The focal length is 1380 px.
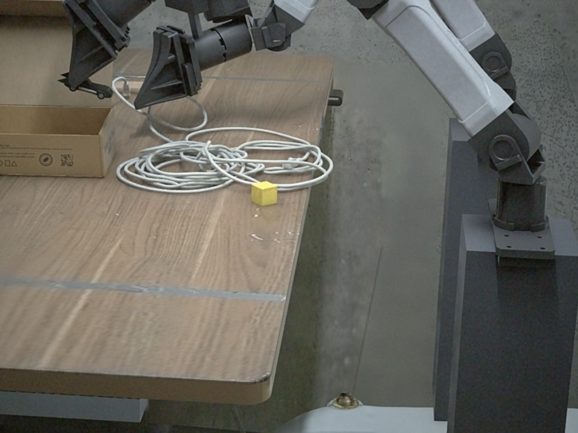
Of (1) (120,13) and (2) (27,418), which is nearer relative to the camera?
(1) (120,13)

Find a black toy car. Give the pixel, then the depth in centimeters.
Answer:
[87, 84], 186.8 centimeters

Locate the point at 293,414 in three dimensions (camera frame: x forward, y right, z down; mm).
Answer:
(2969, 9, 426)

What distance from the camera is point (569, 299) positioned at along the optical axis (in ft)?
5.539

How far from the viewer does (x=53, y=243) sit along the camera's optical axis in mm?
1660

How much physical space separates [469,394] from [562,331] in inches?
5.61

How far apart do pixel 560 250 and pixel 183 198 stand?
500 mm

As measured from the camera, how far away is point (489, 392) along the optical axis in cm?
173.6

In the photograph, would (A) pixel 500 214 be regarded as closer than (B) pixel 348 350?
Yes

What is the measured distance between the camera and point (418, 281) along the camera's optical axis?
284.8cm

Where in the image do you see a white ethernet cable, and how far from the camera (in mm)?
(178, 150), 1979 mm

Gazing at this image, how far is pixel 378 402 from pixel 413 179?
0.505 meters

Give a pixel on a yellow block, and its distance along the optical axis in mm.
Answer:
[265,194], 1808 mm

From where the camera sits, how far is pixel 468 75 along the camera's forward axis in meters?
1.680

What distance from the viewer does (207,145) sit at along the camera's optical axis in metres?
1.929

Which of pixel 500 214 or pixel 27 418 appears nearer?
pixel 500 214

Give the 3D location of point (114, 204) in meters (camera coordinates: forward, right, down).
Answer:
(1.803, -0.229, -0.015)

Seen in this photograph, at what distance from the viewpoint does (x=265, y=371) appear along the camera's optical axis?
4.382 feet

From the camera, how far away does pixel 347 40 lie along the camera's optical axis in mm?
2696

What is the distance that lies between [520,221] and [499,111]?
140 mm
